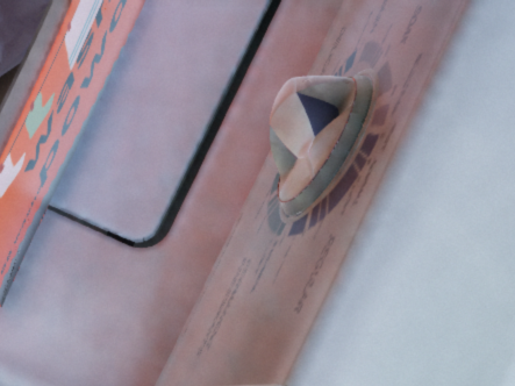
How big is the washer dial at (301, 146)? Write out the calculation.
Real size ≈ 5.6 cm
Opposite edges: (277, 195), (337, 76)
Size in the image = √((337 − 277)² + (195 − 76)²) = 133 px
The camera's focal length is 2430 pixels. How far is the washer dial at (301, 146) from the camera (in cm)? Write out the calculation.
Depth = focal length × real size / size in the image = 2430 × 5.6 / 133 = 102.3 cm
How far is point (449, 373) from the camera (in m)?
0.891
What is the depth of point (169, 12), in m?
1.108
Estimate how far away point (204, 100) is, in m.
1.099
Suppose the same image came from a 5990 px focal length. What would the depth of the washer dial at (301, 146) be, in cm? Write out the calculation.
Depth = focal length × real size / size in the image = 5990 × 5.6 / 133 = 252.2 cm
